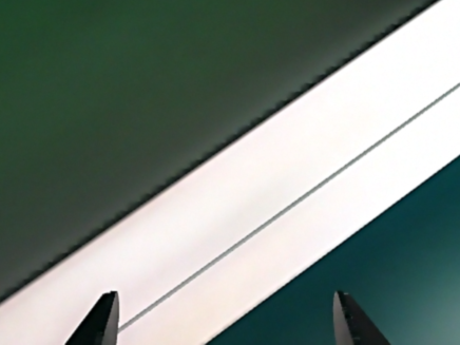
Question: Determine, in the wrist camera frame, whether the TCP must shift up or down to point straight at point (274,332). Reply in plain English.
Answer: Camera frame says down.

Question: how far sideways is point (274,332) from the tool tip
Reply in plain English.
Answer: 0.014 m right or so.

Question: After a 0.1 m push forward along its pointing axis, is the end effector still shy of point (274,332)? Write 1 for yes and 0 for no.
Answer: 0

